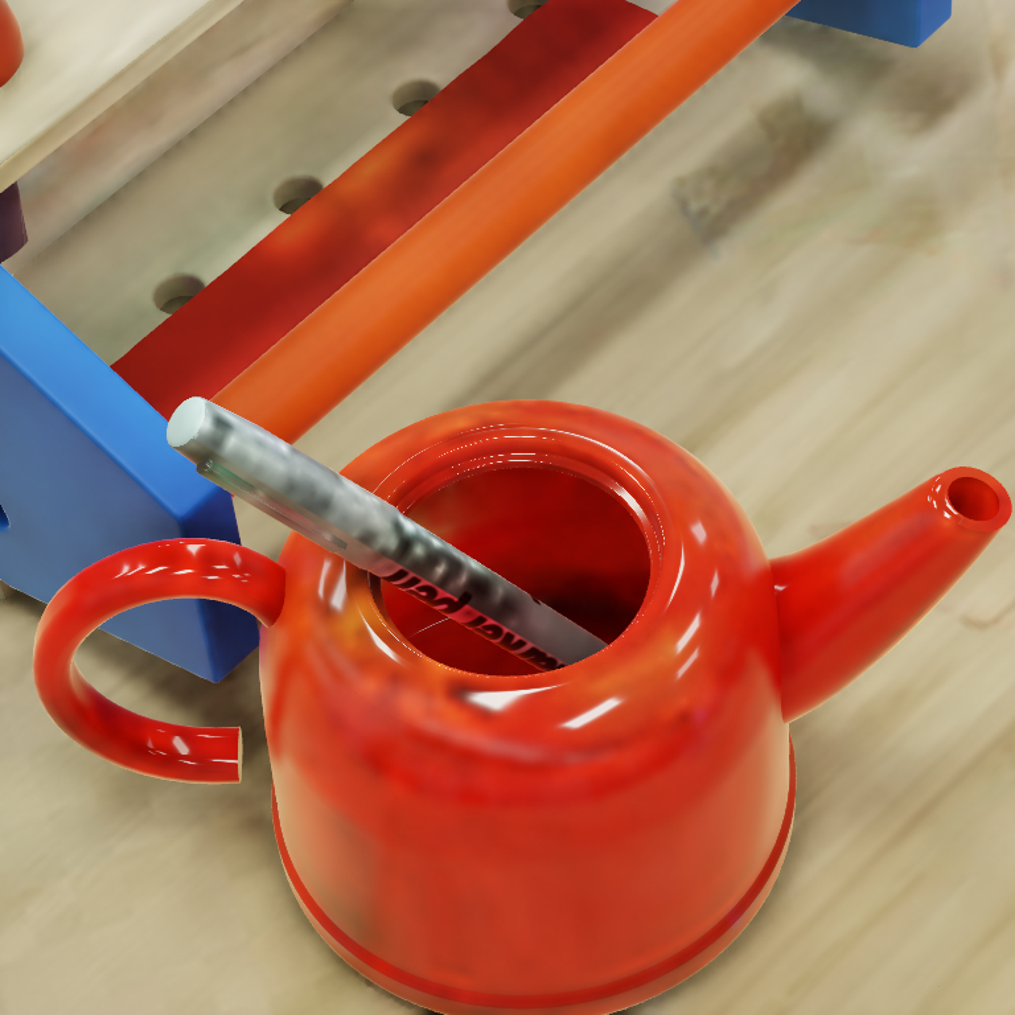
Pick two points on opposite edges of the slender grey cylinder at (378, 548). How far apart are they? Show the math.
Actual size: about 1.2 cm
Edge pixels: (366, 569), (400, 512)
Apparent size = sqrt((400 - 366)^2 + (569 - 512)^2) = 66 px
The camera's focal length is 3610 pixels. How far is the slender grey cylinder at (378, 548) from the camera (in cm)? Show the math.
Distance = focal length * actual size / apparent size = 3610 * 1.2 / 66 = 65.6 cm
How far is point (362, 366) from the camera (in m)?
0.742
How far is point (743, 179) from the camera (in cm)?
85.0
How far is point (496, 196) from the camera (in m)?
0.760
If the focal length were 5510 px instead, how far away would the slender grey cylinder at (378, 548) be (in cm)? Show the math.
Distance = focal length * actual size / apparent size = 5510 * 1.2 / 66 = 100.2 cm
